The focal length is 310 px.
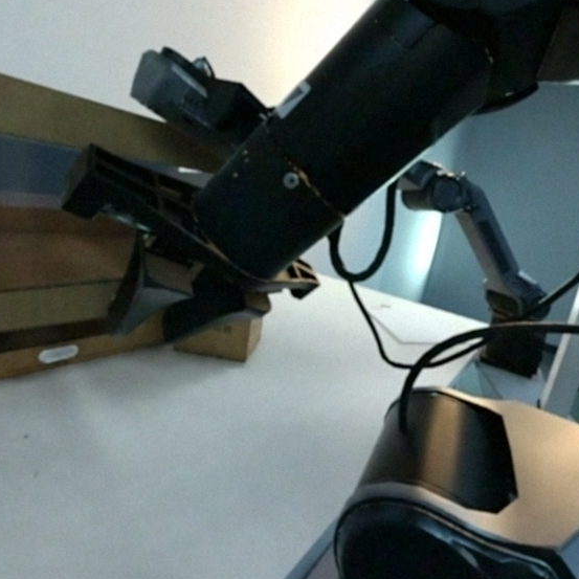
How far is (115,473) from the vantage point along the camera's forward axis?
10.86 inches

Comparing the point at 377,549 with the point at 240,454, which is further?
the point at 240,454

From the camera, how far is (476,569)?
96 millimetres

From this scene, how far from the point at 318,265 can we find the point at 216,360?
116.0 centimetres

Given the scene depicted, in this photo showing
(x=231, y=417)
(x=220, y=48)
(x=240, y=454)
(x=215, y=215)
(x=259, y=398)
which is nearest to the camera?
(x=215, y=215)

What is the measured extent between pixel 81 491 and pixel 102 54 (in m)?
0.836

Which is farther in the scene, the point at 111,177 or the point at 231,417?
the point at 231,417

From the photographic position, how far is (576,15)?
0.084 metres

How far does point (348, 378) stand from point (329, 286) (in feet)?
1.878

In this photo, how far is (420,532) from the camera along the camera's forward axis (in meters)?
0.103

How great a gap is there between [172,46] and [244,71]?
245 mm

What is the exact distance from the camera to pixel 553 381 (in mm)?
345

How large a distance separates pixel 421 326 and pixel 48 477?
718 millimetres

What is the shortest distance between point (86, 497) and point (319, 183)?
293 millimetres

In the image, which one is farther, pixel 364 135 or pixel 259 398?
pixel 259 398

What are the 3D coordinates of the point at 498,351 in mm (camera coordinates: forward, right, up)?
(613, 406, -114)

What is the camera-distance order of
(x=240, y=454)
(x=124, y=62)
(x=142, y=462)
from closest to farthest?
(x=142, y=462) → (x=240, y=454) → (x=124, y=62)

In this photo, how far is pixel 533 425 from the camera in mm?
140

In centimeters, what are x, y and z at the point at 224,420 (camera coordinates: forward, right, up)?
(35.7, -7.1, -14.1)

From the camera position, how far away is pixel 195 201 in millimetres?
142

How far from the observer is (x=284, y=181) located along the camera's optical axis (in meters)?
0.117

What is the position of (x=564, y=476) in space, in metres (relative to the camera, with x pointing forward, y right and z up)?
(0.110, 0.094, -0.063)

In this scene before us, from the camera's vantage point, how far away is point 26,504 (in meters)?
0.242
